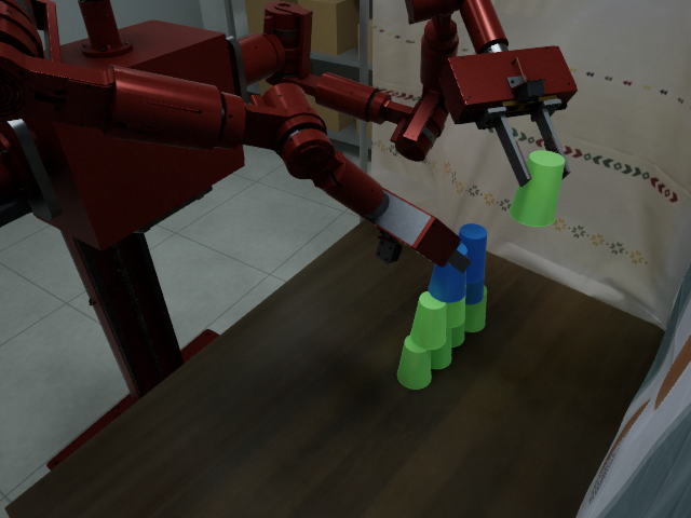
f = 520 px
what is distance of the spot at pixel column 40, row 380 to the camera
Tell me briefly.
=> About 186 cm from the camera.
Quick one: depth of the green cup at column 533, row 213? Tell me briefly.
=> Estimated at 66 cm.
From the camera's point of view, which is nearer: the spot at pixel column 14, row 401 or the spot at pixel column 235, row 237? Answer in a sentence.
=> The spot at pixel column 14, row 401 is the nearer one.
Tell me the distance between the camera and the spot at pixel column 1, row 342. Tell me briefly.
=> 201 cm.
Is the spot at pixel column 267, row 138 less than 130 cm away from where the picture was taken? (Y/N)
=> Y
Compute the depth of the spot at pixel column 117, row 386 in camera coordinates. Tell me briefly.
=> About 183 cm from the camera.
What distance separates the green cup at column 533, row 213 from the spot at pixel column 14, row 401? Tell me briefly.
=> ~186 cm
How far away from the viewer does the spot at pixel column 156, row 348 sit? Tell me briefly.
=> About 131 cm.
